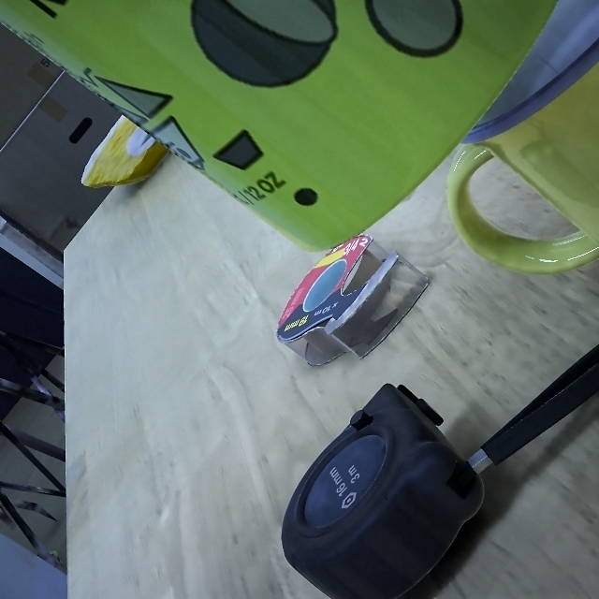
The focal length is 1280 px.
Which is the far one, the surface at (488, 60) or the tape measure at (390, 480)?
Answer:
tape measure at (390, 480)
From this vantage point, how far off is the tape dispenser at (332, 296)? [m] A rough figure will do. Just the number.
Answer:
0.55
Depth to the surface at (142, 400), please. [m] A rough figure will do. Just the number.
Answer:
0.77
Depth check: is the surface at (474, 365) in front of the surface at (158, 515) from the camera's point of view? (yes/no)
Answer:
Yes
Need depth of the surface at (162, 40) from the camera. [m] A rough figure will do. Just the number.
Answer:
0.22
